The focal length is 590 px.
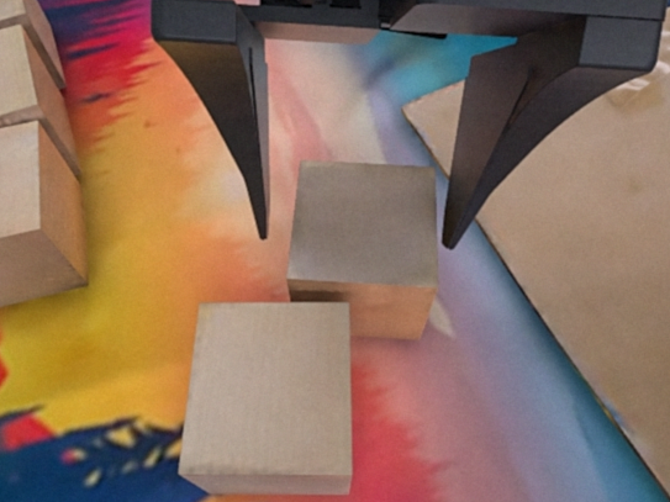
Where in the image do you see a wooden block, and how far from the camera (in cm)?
(342, 207), 24.3 cm

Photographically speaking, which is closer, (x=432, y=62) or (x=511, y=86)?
(x=511, y=86)

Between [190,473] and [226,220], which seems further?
[226,220]

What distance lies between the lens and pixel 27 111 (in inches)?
10.77

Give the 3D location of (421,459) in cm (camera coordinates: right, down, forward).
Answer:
(3.6, 8.7, 25.7)

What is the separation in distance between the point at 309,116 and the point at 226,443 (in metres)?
0.20

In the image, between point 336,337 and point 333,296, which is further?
point 333,296

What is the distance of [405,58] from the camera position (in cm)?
36.5

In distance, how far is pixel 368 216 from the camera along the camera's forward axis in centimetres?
24.1

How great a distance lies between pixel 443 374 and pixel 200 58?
18.3 cm

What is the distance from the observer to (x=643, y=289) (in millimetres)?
282

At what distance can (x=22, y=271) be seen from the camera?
26.5 centimetres

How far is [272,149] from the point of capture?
0.33 m

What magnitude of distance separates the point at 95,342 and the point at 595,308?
0.764 ft

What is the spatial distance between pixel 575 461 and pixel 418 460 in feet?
0.21

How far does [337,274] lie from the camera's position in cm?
23.0

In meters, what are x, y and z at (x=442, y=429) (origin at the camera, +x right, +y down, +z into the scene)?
(0.046, 0.077, 0.263)

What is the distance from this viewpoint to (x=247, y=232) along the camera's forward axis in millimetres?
307
